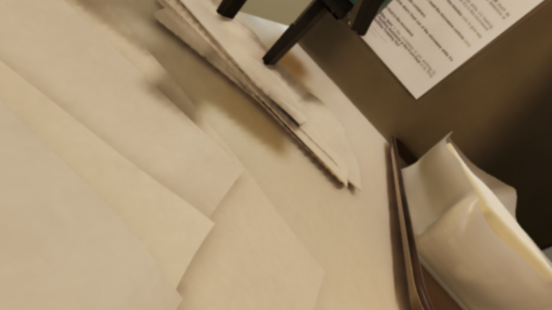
pixel (115, 309) distance from lens	6.7 centimetres
nearest pick (pixel (386, 92), the dark brown tray seen at (427, 308))	The dark brown tray seen at (427, 308)
which farther pixel (106, 282) vs pixel (80, 145)	Pixel (80, 145)
spatial distance the dark brown tray seen at (427, 308) to pixel (132, 128)	17.6 centimetres
3D dist pixel (99, 7) to pixel (115, 309)	15.9 centimetres
3D dist pixel (106, 282) to pixel (7, 250)	2.1 centimetres
